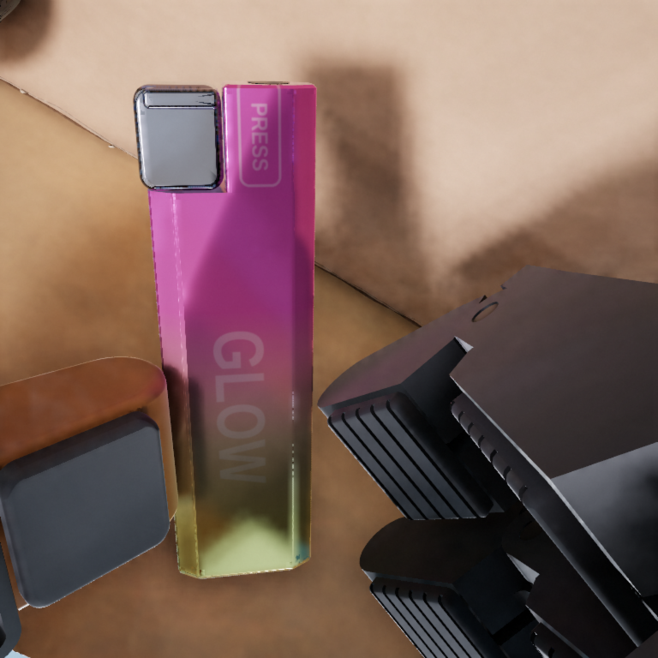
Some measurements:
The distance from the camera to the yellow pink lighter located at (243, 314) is 0.100 m.
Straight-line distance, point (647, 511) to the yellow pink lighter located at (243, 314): 0.066 m.
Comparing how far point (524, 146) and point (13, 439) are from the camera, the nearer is point (13, 439).
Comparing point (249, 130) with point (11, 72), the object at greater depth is point (11, 72).
